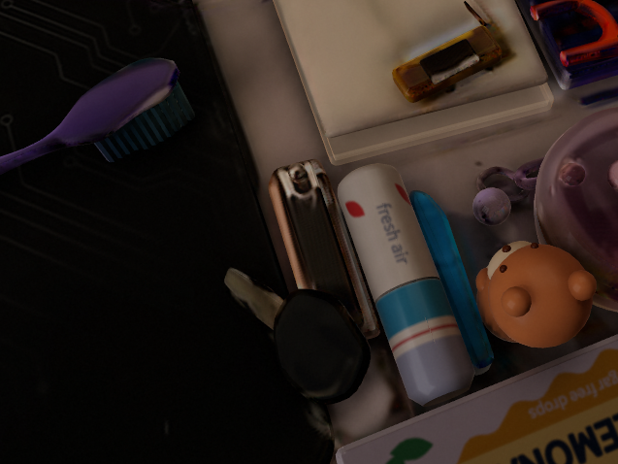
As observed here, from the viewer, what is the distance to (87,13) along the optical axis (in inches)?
9.63

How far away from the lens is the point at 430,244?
0.201 m

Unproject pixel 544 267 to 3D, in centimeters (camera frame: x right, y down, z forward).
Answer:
(5.1, 0.8, 16.5)

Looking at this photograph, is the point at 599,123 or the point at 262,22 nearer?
the point at 599,123

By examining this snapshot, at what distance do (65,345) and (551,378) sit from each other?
0.397 feet

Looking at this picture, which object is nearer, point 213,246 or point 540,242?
point 540,242

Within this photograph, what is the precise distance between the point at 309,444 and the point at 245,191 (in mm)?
70

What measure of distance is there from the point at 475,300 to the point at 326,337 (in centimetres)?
4.2

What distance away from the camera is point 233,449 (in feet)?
0.637

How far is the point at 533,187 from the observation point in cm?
20.1

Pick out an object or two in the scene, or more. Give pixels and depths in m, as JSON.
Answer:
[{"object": "purple toothbrush", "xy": [139, 96], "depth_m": 0.210}, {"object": "white blue cylinder", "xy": [365, 208], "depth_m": 0.195}]

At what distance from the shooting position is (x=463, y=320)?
18.9cm

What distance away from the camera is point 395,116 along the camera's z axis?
213 millimetres

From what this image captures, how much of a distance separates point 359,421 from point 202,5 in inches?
5.30

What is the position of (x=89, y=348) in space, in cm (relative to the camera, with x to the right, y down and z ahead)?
(-5.4, 2.9, 20.7)

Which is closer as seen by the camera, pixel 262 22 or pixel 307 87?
pixel 307 87

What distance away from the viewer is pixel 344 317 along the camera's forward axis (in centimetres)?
18.9

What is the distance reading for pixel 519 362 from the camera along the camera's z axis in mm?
194
